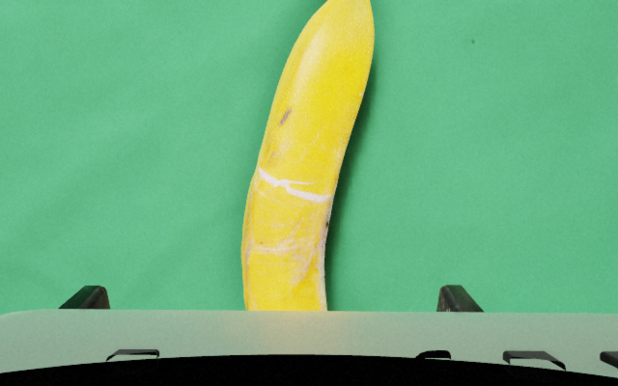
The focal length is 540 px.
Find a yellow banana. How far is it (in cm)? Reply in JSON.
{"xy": [299, 147], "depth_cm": 19.1}
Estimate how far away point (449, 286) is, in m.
0.140
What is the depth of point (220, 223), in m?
0.223
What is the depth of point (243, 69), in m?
0.217
